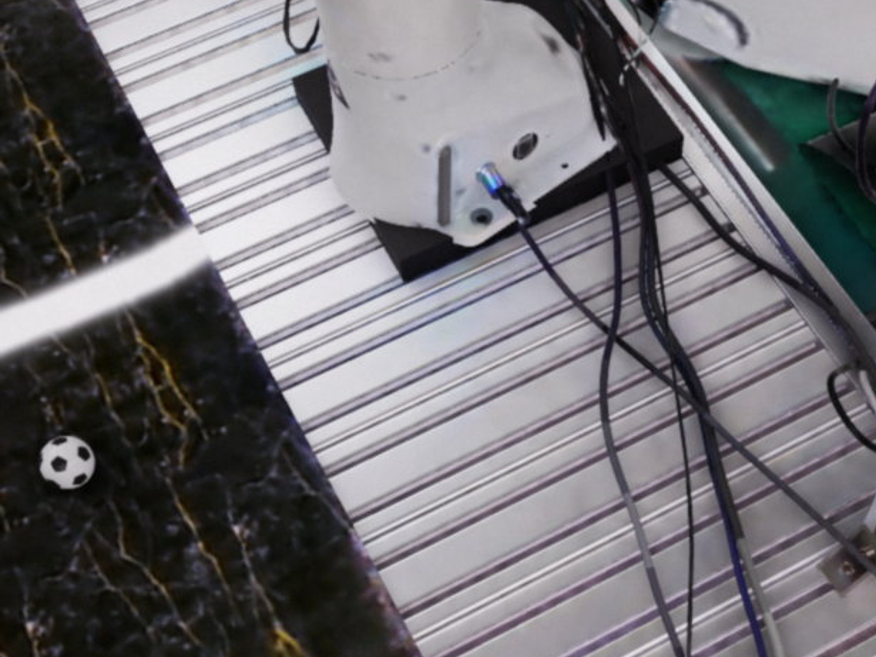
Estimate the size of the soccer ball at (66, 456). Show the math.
Real span ≈ 3.6 cm
Edge pixels: (66, 436), (66, 488)
Span in pixels = 488 - 436 = 52 px
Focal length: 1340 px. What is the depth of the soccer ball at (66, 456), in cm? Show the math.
Depth = focal length × real span / span in pixels = 1340 × 3.6 / 52 = 92.8 cm
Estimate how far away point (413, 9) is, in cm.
82.4
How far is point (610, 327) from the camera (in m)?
0.95
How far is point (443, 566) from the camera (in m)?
0.90
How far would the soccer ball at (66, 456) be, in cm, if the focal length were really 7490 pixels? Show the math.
Depth = focal length × real span / span in pixels = 7490 × 3.6 / 52 = 518.5 cm
